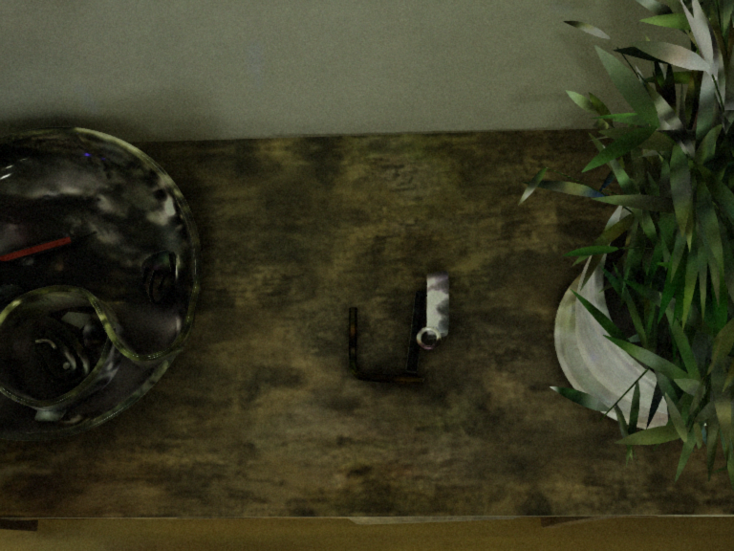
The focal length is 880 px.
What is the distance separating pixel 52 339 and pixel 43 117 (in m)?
0.20

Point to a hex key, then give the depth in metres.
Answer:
[353,337], 0.768 metres

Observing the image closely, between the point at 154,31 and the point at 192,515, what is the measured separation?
0.39m

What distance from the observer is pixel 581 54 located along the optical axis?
2.319 feet

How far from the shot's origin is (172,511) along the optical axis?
0.74m

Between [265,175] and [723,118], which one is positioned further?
[265,175]

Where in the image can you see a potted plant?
[652,280]

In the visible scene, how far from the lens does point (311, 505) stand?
2.407 ft

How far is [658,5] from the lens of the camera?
50.5 centimetres

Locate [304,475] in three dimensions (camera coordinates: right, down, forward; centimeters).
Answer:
(-5.3, 16.9, 74.1)

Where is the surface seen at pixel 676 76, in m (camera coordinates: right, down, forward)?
(0.186, -0.120, 0.530)

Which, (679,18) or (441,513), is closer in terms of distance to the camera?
(679,18)

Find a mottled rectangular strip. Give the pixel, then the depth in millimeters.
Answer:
(439,309), 756 millimeters

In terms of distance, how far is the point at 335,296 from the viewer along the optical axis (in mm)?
788

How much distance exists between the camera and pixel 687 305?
38.6cm

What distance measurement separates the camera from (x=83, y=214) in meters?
0.81

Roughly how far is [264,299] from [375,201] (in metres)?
0.14

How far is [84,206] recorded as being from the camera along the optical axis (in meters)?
0.81

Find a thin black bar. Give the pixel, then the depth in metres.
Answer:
(415, 359), 0.752 metres

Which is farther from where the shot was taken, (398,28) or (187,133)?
(187,133)

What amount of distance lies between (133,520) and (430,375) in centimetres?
90.6
